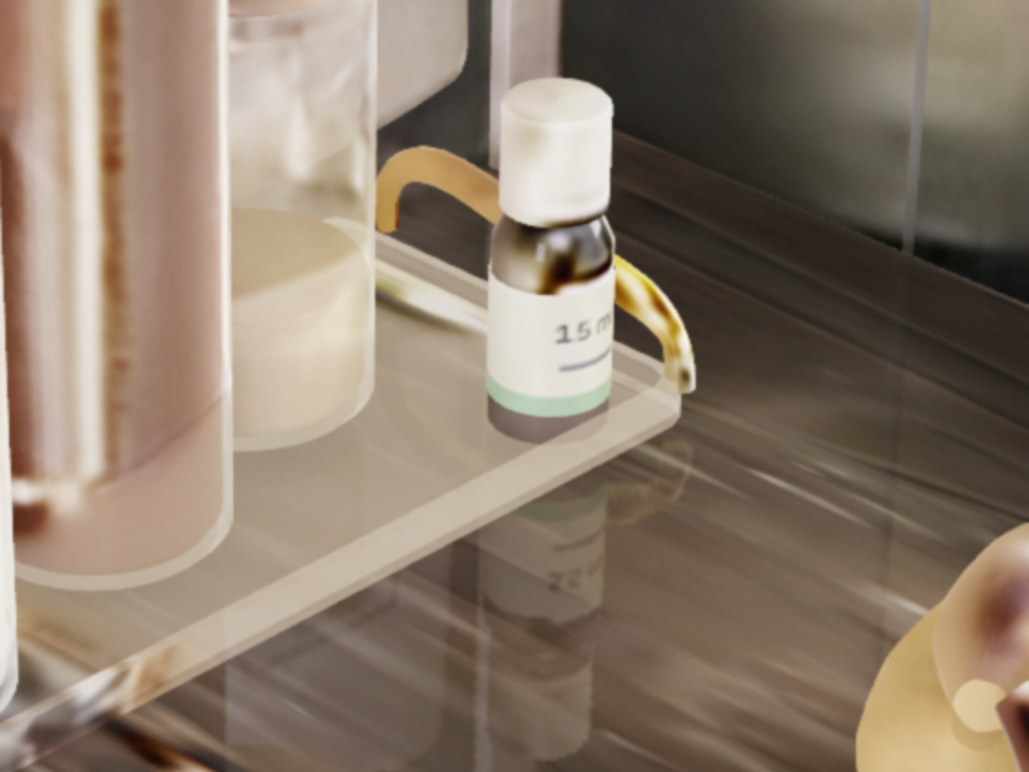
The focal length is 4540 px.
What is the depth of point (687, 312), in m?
1.025
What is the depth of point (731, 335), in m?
1.015
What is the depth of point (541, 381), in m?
0.956
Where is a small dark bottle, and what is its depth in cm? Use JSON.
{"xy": [570, 343], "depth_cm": 95.2}
